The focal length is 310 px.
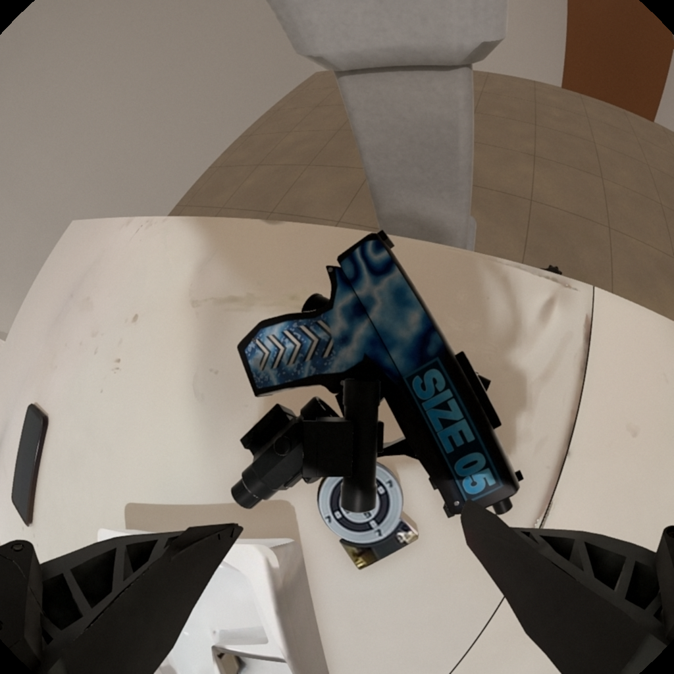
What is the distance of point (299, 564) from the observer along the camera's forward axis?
0.14m

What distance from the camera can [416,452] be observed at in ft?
0.44

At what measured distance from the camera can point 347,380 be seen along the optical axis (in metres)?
0.14

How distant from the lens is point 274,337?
0.17m

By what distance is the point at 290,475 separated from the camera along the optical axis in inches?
5.90

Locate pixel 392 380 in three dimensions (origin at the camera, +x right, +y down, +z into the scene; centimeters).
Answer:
(2.6, 2.0, 14.2)

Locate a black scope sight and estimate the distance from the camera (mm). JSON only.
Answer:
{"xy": [280, 448], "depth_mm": 149}

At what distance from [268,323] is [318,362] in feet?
0.13

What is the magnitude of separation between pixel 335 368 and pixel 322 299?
0.05 meters

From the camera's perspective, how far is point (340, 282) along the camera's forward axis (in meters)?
0.16

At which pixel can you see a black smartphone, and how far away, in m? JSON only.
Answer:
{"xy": [29, 466], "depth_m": 0.233}

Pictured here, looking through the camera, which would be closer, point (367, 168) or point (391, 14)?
point (391, 14)

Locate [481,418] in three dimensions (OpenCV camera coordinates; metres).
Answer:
(0.063, 0.036, 0.123)

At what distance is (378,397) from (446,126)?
196mm

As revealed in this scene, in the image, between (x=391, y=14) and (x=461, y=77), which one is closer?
(x=391, y=14)

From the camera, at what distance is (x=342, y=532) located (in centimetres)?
13.9

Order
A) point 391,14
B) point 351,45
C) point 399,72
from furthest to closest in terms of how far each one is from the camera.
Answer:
point 399,72 > point 351,45 > point 391,14

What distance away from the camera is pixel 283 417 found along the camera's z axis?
168 mm

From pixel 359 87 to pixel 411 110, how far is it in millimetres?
41
